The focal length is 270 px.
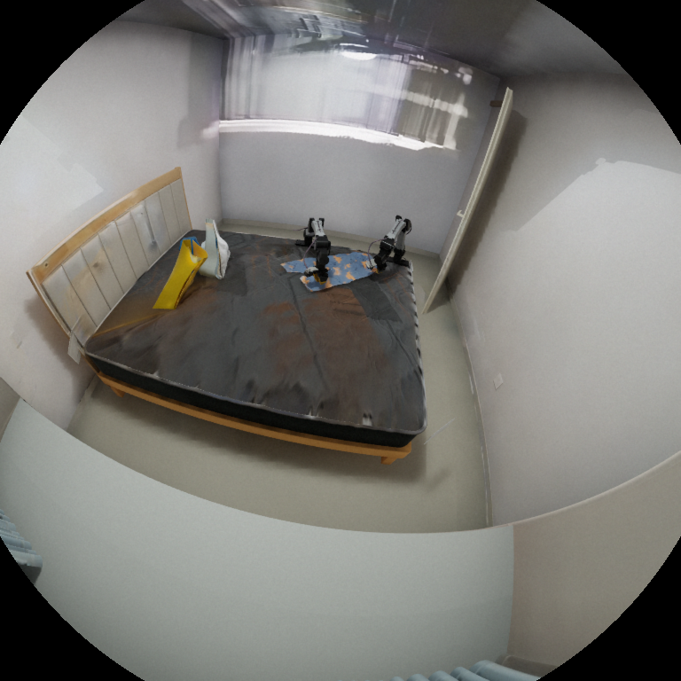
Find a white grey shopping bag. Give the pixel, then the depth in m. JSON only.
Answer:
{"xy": [212, 265], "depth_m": 1.556}

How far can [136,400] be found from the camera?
1483 millimetres

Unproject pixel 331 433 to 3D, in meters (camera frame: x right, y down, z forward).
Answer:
(-0.044, 0.433, 1.215)

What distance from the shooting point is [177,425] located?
57.14 inches

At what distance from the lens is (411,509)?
1335 mm

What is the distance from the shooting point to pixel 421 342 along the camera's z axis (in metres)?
2.232

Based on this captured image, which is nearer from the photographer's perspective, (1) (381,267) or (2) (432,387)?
(1) (381,267)

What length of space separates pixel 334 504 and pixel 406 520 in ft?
1.415

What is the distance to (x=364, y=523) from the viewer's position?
4.133 ft

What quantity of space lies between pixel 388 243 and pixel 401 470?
138.8cm

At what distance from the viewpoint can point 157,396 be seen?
1254 millimetres

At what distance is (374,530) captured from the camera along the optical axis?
123.6 centimetres

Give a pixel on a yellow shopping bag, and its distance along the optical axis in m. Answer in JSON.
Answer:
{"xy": [186, 262], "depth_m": 1.349}

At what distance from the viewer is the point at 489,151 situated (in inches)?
52.16

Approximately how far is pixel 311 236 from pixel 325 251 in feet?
1.741

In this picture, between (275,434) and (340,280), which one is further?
(340,280)

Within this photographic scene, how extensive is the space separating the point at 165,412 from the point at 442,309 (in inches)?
101.12

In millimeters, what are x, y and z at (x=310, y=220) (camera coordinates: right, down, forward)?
(-185, -750, 1570)
